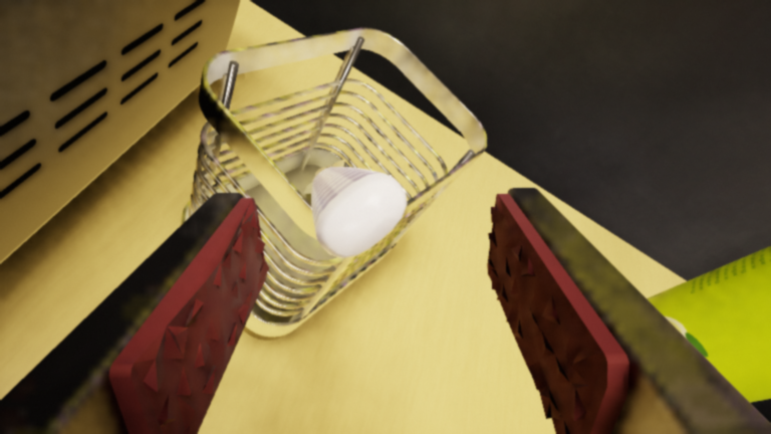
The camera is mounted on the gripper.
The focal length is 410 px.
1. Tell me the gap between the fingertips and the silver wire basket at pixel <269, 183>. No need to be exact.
That's about 5cm.
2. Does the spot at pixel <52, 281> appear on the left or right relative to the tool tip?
The answer is left.
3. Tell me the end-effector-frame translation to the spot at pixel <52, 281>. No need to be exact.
It's 13cm left, 6cm down and 7cm forward.
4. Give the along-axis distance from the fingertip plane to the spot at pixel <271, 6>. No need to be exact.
42cm or so.
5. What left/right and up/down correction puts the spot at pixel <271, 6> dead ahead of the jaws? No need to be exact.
12cm left and 5cm up.
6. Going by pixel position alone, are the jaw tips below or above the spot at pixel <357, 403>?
In the frame, the jaw tips are above the spot at pixel <357, 403>.
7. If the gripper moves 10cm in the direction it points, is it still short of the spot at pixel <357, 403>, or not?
no
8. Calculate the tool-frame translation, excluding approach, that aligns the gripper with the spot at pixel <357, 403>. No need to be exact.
Shift 1cm left and 13cm down.
